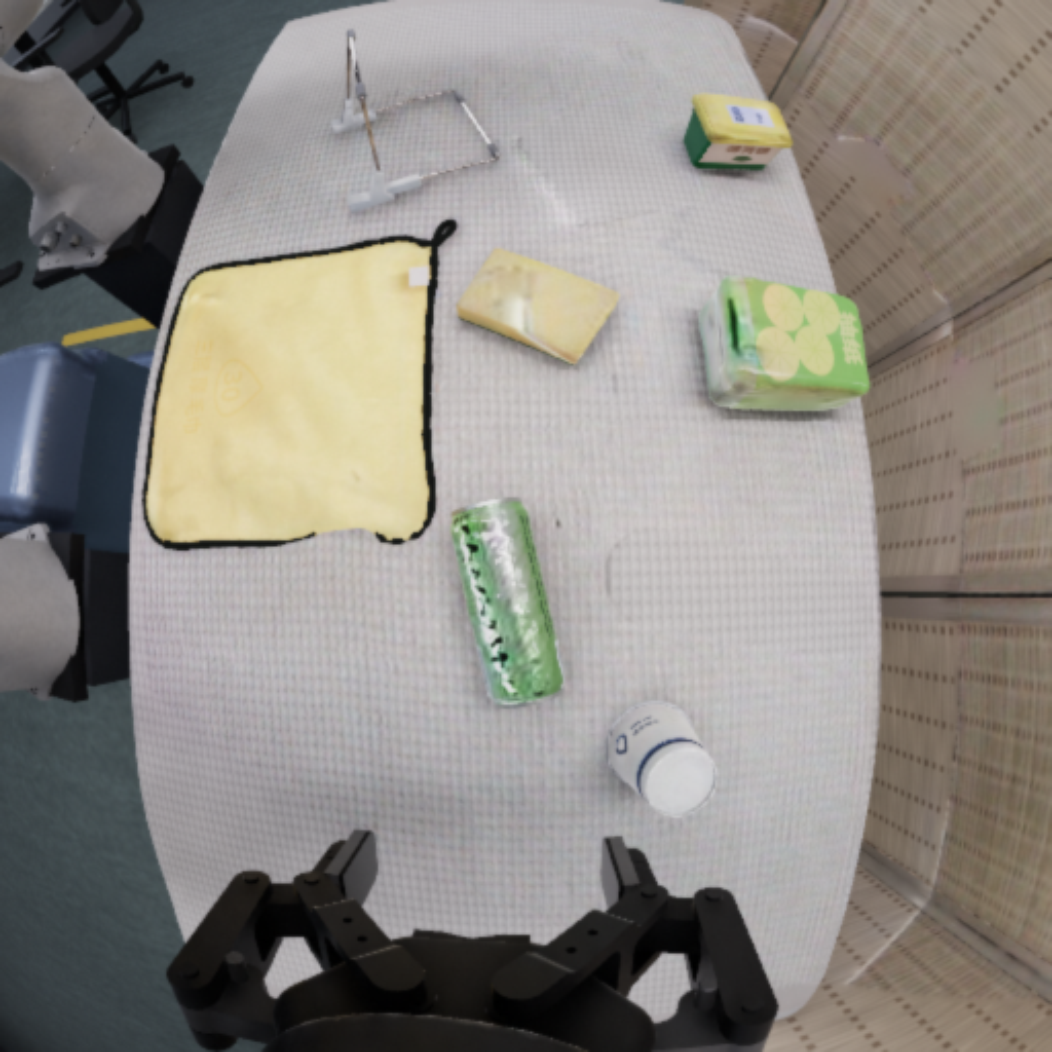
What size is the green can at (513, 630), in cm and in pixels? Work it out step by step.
Physical size ≈ 13.9 cm
Edge pixels: (484, 501), (530, 704)
Apparent size = √((530 − 484)² + (704 − 501)²) = 208 px
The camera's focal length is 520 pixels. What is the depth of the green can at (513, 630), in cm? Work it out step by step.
Depth = focal length × physical size / apparent size = 520 × 13.9 / 208 = 34.8 cm
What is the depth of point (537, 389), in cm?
40.8
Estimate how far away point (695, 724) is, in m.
0.38
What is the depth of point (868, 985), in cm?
35.3
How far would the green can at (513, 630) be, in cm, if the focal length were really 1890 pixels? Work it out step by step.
Depth = focal length × physical size / apparent size = 1890 × 13.9 / 208 = 126.3 cm
